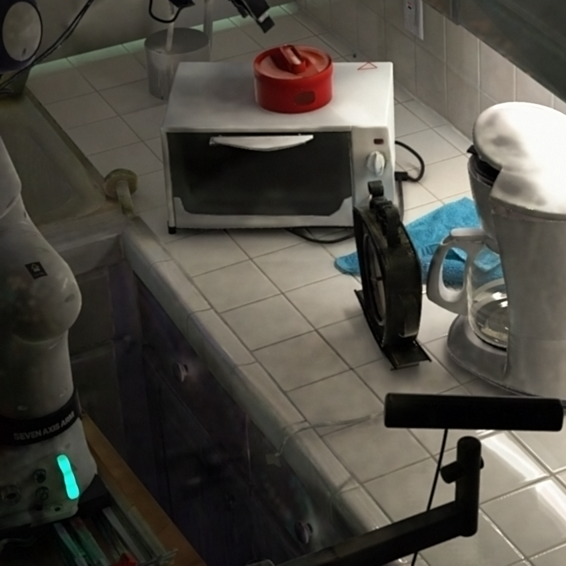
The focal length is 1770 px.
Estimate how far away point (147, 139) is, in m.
3.060
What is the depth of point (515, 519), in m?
2.176
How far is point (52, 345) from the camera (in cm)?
222.3
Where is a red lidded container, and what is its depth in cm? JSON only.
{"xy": [279, 67], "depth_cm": 271.1}
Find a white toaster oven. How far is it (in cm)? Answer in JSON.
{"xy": [299, 163], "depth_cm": 269.3}
